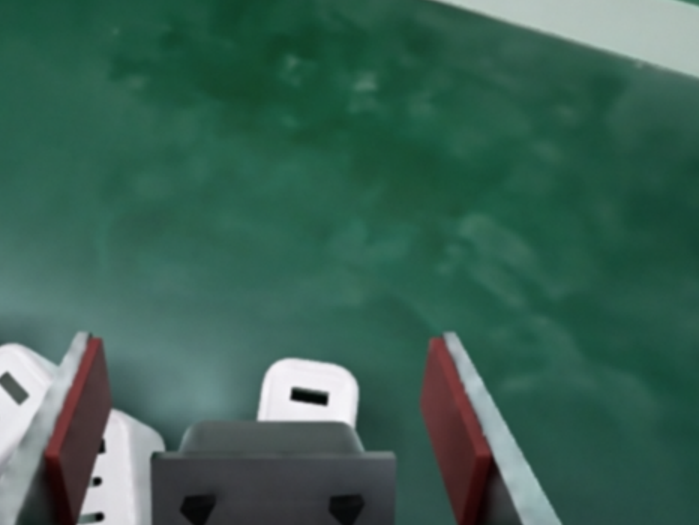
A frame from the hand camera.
Measured from the camera, the surface at <491, 447> is 134 millimetres away.
The surface at <491, 447> and the surface at <449, 429> are 18 millimetres apart.
Of the surface at <456, 426> and the surface at <227, 494>, the lower depth value goes to the surface at <227, 494>.
From where the picture was taken, the surface at <449, 429> is about 151 millimetres away.
The depth of the surface at <173, 470> is 67 millimetres.
From the surface at <227, 494> to the surface at <456, 426> it is 86 millimetres.
From where the picture was taken, the surface at <471, 375> is about 154 millimetres away.
The depth at the surface at <71, 395> is 136 millimetres.
